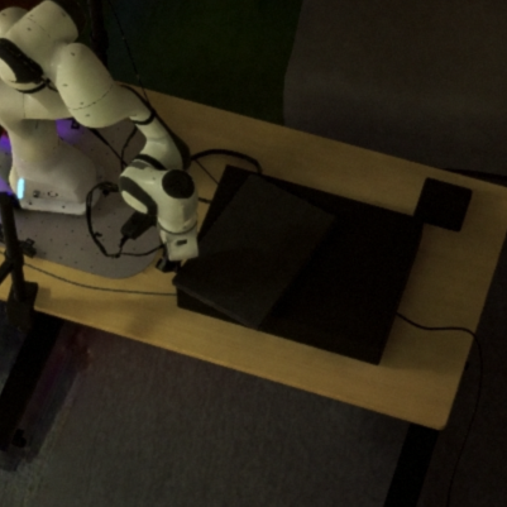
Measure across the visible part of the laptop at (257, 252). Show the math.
Real size ≈ 23.2 cm
Edge pixels: (214, 222), (294, 279)
Size in the image = sqrt((294 - 214)^2 + (279 - 222)^2) = 98 px
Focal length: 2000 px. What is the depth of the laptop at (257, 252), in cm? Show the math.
Distance from the camera = focal length * real size / size in the image = 2000 * 23.2 / 98 = 473.5 cm
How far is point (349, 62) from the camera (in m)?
5.333
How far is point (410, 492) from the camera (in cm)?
515.1
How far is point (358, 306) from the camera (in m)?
4.467
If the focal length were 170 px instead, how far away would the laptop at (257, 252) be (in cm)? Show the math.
Distance from the camera = focal length * real size / size in the image = 170 * 23.2 / 98 = 40.2 cm
